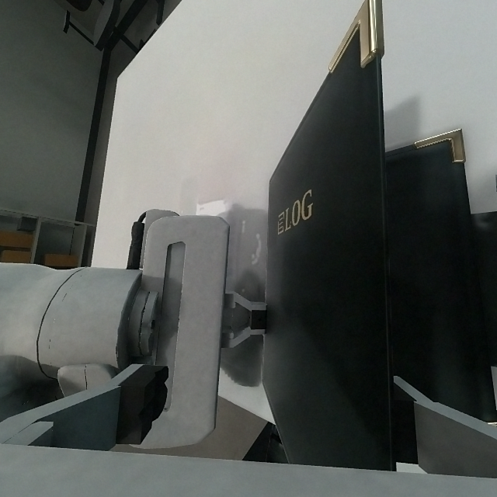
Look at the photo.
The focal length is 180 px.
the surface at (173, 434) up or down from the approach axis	down
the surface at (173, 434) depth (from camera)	5.9 inches
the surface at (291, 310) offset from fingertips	right: 0.9 inches, up: 0.8 inches, forward: 1.9 inches
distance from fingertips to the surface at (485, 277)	6.8 inches
